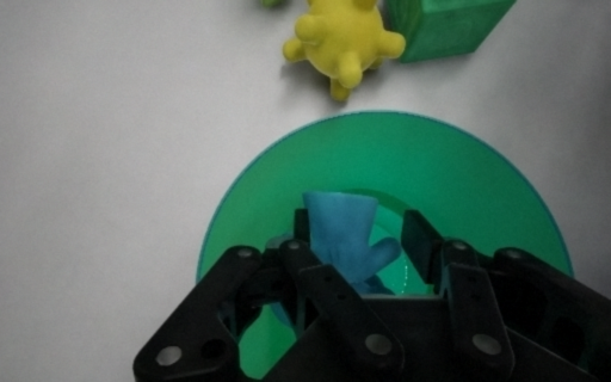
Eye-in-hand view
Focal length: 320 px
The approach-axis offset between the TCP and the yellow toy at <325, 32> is 0.039 m.
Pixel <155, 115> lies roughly 0.161 m from the fingertips.
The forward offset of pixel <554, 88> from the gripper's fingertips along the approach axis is 0.071 m.
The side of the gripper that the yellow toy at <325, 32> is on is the left.
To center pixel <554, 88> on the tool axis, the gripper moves 0.149 m right and 0.067 m up.
